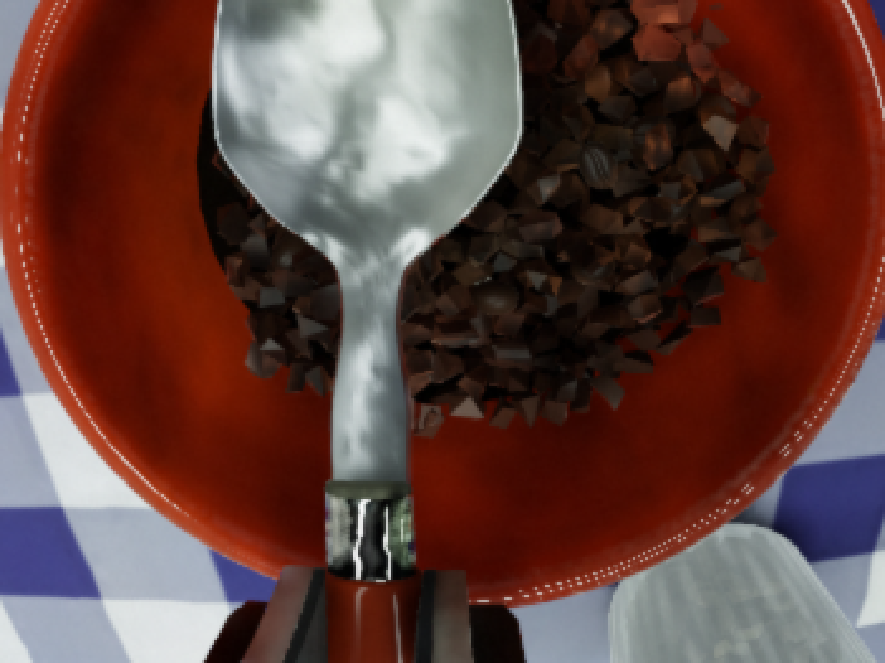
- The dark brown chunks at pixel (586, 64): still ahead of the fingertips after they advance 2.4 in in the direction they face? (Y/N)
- N.
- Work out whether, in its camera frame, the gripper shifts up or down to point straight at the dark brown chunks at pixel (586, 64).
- Aiming the end effector at the dark brown chunks at pixel (586, 64) requires, in the camera image, a move up.
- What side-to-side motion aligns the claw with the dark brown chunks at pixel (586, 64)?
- Compared with the fingertips, the dark brown chunks at pixel (586, 64) sits off to the side by 1.5 in right.
